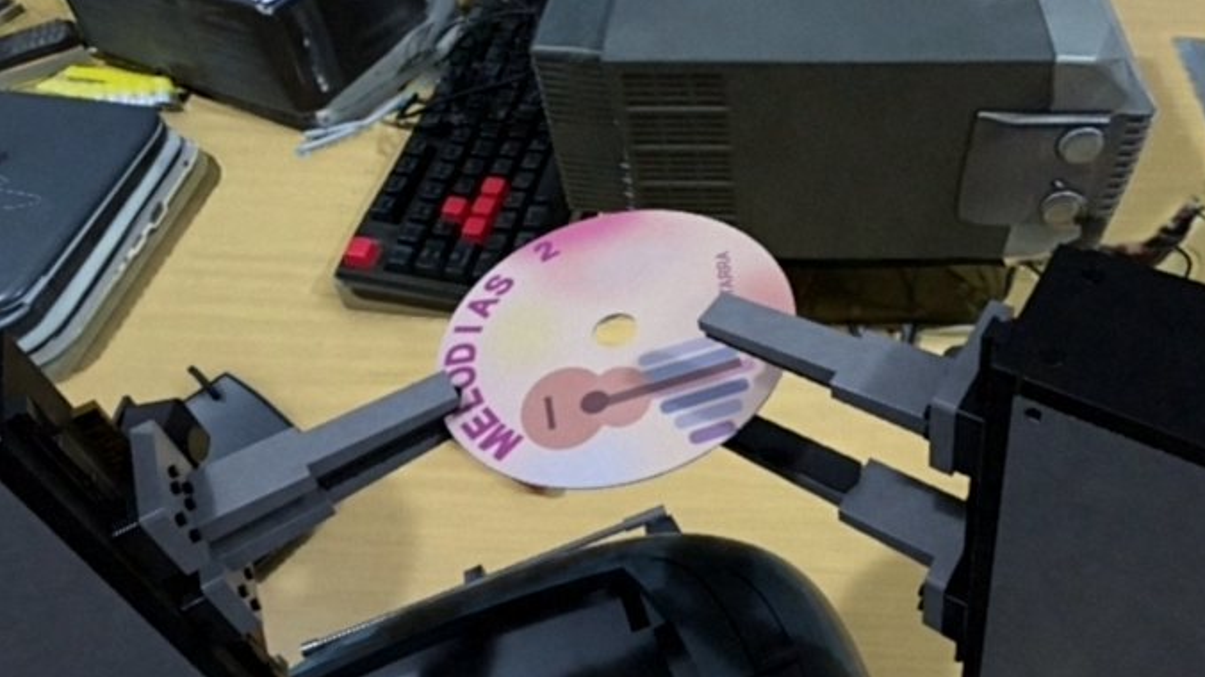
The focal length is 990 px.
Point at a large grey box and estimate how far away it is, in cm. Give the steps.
Location: (926, 150)
Edge pixels: (540, 93), (1149, 93)
Apparent size = 1149 - 540 = 609 px
Real size ≈ 31.7 cm
Depth = focal length * real size / apparent size = 990 * 31.7 / 609 = 51.5 cm
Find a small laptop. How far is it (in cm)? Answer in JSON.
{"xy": [150, 180], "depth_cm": 69.7}
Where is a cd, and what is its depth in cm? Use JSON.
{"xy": [647, 273], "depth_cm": 34.8}
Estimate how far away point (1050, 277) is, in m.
0.22
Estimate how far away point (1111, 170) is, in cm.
52.0
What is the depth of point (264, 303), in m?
0.67
